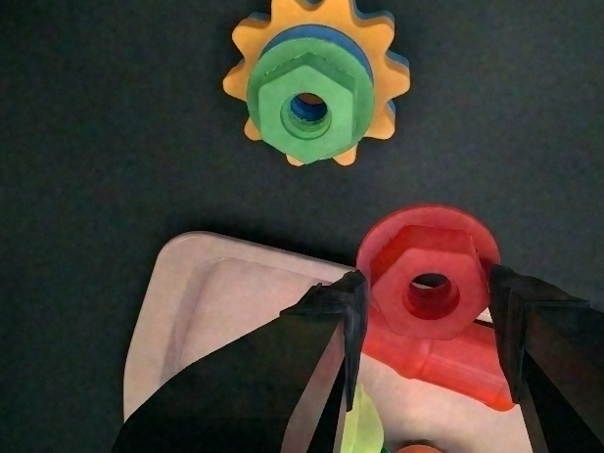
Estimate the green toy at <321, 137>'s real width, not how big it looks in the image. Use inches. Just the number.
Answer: 1.3
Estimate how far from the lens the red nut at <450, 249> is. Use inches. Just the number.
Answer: 5.4
